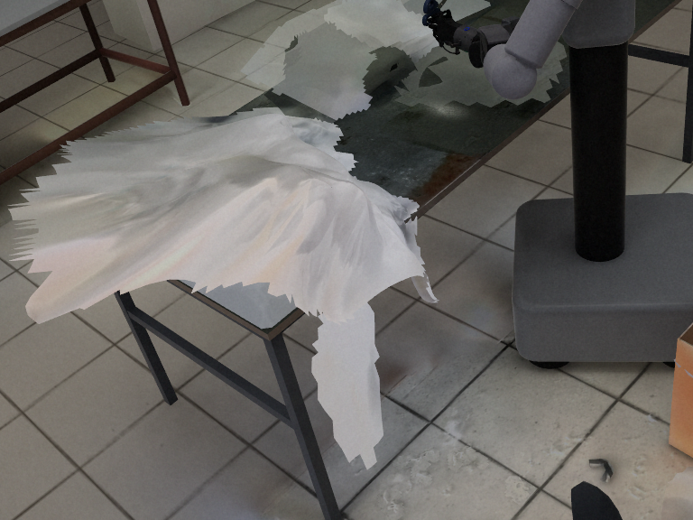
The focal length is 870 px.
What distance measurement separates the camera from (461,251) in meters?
2.834

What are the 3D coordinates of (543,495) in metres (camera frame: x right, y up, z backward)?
(0.471, -0.562, -2.077)

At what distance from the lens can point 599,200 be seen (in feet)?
7.151

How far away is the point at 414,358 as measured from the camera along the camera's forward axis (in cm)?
250.0

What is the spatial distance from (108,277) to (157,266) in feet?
0.332

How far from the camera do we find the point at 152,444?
2431 millimetres

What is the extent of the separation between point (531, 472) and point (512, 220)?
1.020 m

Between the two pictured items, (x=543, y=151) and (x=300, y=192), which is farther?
(x=543, y=151)

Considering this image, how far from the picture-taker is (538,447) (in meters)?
2.186

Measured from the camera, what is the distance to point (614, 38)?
6.143ft

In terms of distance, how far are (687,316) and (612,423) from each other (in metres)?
0.327

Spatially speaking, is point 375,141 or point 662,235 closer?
point 375,141

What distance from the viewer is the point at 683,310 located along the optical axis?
213.7 centimetres

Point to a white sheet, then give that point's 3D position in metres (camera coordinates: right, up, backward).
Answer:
(342,44), at (-0.011, 0.575, -2.317)

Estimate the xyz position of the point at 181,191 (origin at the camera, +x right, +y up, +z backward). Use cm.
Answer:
(-32.7, 13.5, -172.2)

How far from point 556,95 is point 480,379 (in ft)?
2.593

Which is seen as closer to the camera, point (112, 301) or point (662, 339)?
point (662, 339)

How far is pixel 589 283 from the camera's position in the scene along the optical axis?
2251mm
